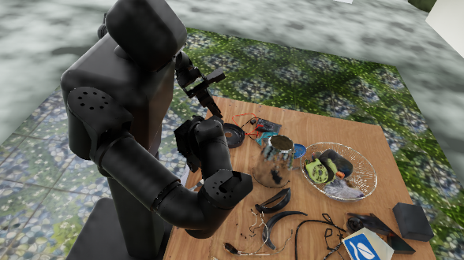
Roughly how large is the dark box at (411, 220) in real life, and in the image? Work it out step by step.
True span ≈ 14.9 cm
Endpoints: (404, 203), (420, 240)
Span in the image = sqrt((420 - 404)^2 + (240 - 203)^2) = 40 px
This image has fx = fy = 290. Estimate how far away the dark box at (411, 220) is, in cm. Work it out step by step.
Depth = focal length * true span / span in the image = 290 * 14.9 / 40 = 108.0 cm
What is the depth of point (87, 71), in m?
0.62
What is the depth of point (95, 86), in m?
0.61
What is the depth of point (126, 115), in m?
0.57
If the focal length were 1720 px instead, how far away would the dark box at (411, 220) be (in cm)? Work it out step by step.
Depth = focal length * true span / span in the image = 1720 * 14.9 / 40 = 640.7 cm
